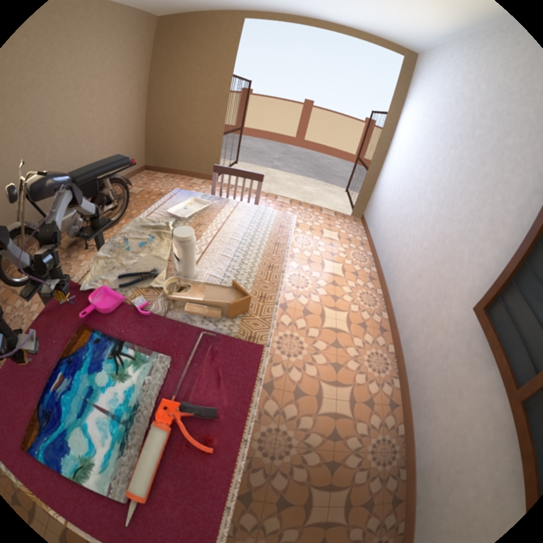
Measured in 3D, the distance from the blue handled glass nippers at (154, 273) to the mosaic panel at (96, 447) is 0.68 meters.
Seen from the camera, the white plastic tray at (194, 206) lies at a depth of 1.41 meters.
The distance from the camera to the beige towel at (140, 257) comes out to 0.98 meters.
The camera is separated from the pink dustpan at (103, 304) by 0.75 meters.
Relative to the camera, the light brown container at (227, 297) sits at a depth of 0.83 meters.
As far as I can tell, the blue handled glass nippers at (154, 273) are 0.90 meters from the camera.
